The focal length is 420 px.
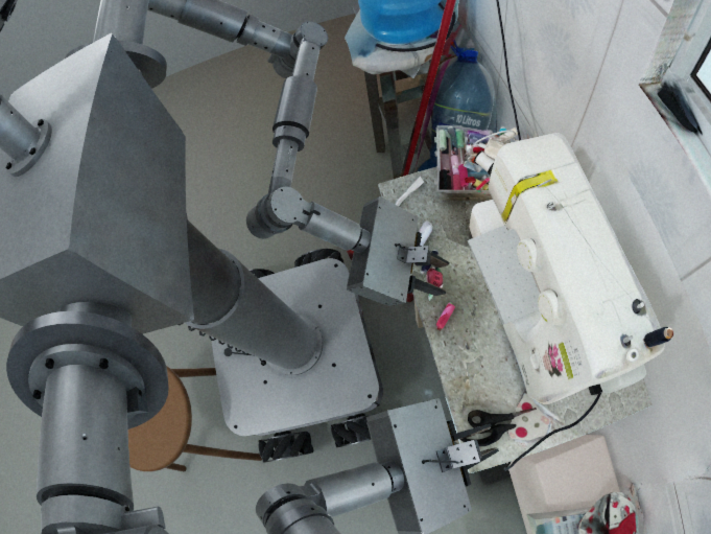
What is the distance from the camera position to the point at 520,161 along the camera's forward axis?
0.540 metres

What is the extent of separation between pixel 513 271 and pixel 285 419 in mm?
817

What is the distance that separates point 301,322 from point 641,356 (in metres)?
0.844

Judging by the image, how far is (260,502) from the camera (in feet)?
1.099

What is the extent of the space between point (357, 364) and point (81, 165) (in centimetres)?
100.0

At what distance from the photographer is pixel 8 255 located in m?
0.289

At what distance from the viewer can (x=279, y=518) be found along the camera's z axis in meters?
0.308

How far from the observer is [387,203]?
65.2 centimetres

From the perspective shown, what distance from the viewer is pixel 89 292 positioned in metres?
0.347

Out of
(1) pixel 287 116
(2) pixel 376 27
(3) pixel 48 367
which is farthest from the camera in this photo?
(2) pixel 376 27

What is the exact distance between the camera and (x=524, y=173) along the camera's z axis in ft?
1.749

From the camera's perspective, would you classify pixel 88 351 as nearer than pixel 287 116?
Yes

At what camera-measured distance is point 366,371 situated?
119.6 centimetres

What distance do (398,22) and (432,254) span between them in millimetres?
625

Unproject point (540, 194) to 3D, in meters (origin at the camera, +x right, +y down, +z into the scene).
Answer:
(0.246, -0.095, 0.518)

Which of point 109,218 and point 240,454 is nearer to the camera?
point 109,218

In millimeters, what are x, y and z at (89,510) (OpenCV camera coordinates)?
(-187, 171, 220)

